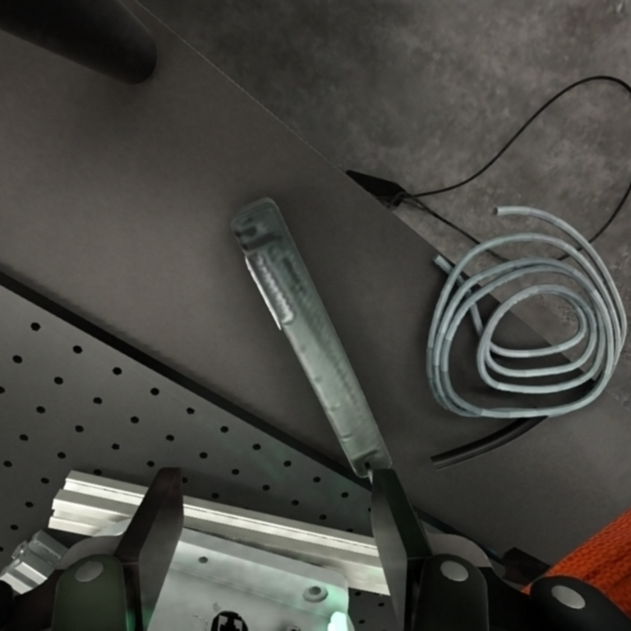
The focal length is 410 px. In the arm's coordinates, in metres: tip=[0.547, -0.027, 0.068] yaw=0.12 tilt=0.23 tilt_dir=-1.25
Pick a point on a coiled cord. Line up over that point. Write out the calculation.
Coiled cord: at (609, 324)
Going straight down, the gripper lands at: (272, 324)
Offset right in the image ≈ 0.208 m
Offset up in the image ≈ 0.000 m
Image right, in the arm's axes = (cos(yaw), sin(yaw)) = (cos(0.12), sin(0.12)) = (0.993, 0.120)
Image up, in the arm's axes = (-sin(yaw), cos(yaw)) = (-0.120, 0.993)
Move = offset right · image right + offset up · image up = 0.208 · (0.993, 0.120) + 0.000 · (-0.120, 0.993) = (0.207, 0.025) m
Goal = tip + move = (0.547, -0.027) + (0.207, 0.025) = (0.754, -0.002) m
Length of the move = √(0.207² + 0.025²) = 0.209 m
Lined up before moving (within 0.02 m)? 0.209 ≥ 0.02, so no
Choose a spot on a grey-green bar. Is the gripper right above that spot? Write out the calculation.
Grey-green bar: at (261, 233)
Going straight down, the gripper lands at: (272, 324)
Offset right in the image ≈ -0.005 m
Offset up in the image ≈ 0.064 m
Image right, in the arm's axes = (cos(yaw), sin(yaw)) = (cos(0.12), sin(0.12)) = (0.993, 0.120)
Image up, in the arm's axes = (-sin(yaw), cos(yaw)) = (-0.120, 0.993)
Move = offset right · image right + offset up · image up = -0.005 · (0.993, 0.120) + 0.064 · (-0.120, 0.993) = (-0.013, 0.063) m
Goal = tip + move = (0.547, -0.027) + (-0.013, 0.063) = (0.534, 0.036) m
Length of the move = √((-0.013)² + 0.063²) = 0.064 m
Lined up (within 0.02 m)? 0.064 ≥ 0.02, so no
